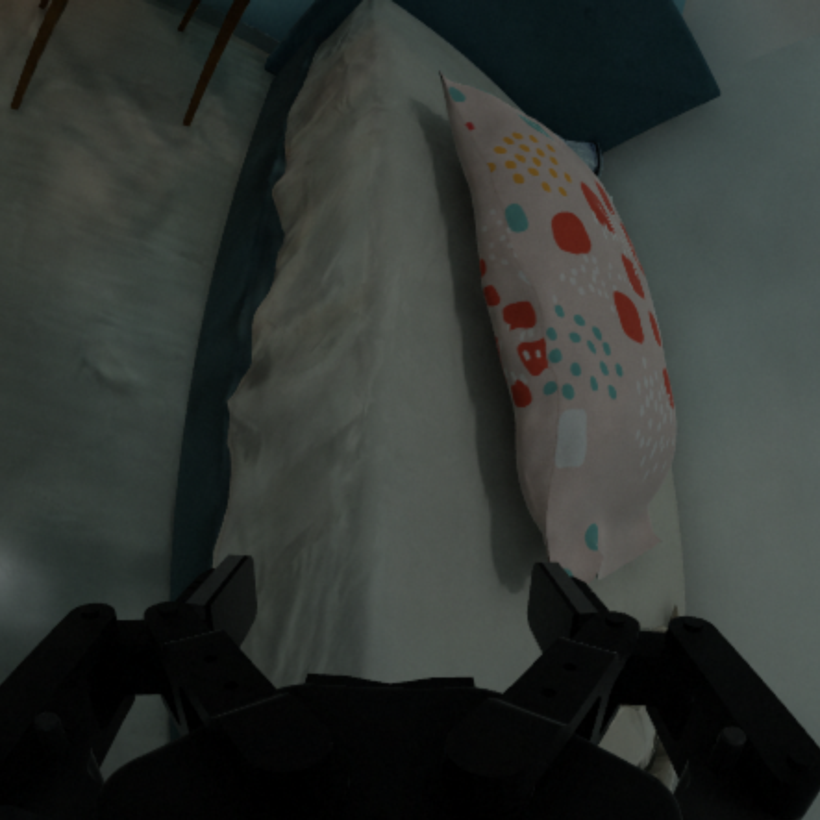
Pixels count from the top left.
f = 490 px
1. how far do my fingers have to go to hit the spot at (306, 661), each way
Left: 7.4 centimeters; down: 16.4 centimeters; forward: 19.6 centimeters
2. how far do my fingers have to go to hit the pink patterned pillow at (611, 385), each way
Right: 21.2 centimeters; up: 5.6 centimeters; forward: 31.1 centimeters
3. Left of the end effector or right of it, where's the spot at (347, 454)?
Left
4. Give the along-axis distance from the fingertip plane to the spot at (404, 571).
22.8 centimeters
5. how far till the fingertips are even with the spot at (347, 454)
26.1 centimeters
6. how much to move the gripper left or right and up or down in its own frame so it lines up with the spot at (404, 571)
Right: 0.6 centimeters; down: 9.4 centimeters
